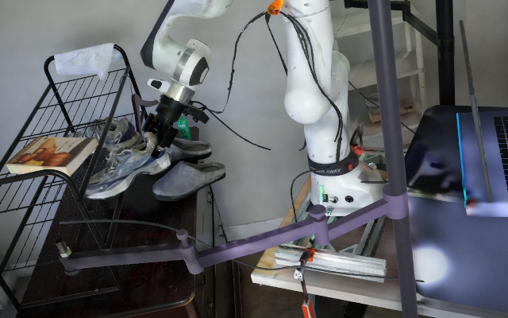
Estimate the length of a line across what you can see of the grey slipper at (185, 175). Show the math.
Real span: about 11.3 cm
Edge pixels: (179, 162), (195, 193)
Span in pixels = sqrt((195 - 179)^2 + (193 - 162)^2) = 35 px
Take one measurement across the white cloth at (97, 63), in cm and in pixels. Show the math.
Real span: about 23.6 cm
Edge pixels: (57, 72), (122, 58)
Span in pixels = sqrt((122 - 57)^2 + (72 - 58)^2) = 66 px
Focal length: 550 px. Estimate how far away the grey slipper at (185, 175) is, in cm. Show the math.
Distance from the camera = focal length * real span / span in pixels = 550 * 11.3 / 35 = 177.6 cm
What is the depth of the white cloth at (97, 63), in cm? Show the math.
Distance from the camera = focal length * real span / span in pixels = 550 * 23.6 / 66 = 196.7 cm
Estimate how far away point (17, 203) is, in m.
2.612
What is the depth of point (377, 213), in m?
0.941
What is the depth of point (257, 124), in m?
2.425
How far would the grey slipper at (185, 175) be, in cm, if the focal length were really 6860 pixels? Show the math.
Distance from the camera = focal length * real span / span in pixels = 6860 * 11.3 / 35 = 2214.8 cm
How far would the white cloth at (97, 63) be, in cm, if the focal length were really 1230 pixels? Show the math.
Distance from the camera = focal length * real span / span in pixels = 1230 * 23.6 / 66 = 439.8 cm
